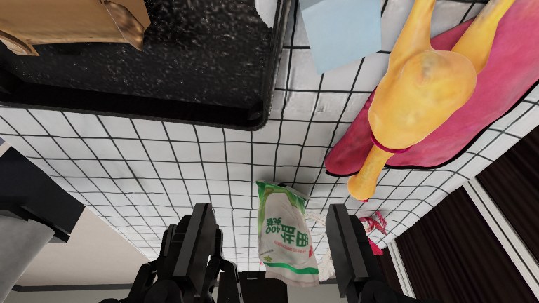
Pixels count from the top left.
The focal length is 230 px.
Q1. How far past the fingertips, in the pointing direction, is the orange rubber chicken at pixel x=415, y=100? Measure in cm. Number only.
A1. 10.7

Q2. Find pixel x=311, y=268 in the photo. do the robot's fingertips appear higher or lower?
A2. higher

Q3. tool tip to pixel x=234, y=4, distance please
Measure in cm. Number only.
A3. 17.4

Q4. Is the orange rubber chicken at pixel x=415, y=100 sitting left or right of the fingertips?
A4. right

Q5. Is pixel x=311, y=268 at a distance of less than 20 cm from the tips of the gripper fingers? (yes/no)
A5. no

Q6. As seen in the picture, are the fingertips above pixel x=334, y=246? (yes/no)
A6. yes

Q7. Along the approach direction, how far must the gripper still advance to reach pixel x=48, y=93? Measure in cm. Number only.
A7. 14.9

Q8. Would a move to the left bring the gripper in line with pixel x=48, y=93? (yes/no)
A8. yes

